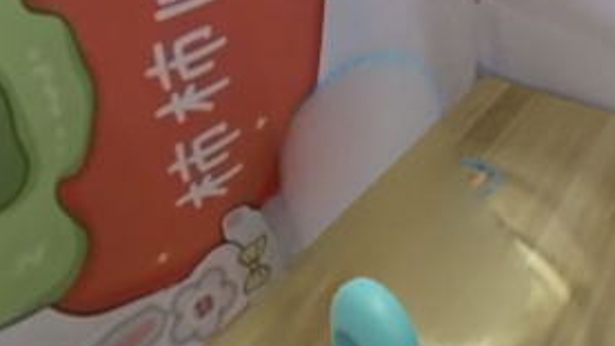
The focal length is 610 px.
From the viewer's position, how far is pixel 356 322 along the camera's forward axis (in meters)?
0.103

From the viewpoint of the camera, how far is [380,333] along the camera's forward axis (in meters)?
0.100

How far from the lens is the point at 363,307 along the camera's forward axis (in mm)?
102

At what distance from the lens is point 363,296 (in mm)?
103

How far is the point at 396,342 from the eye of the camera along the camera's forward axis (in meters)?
0.100

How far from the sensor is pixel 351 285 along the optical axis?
107mm
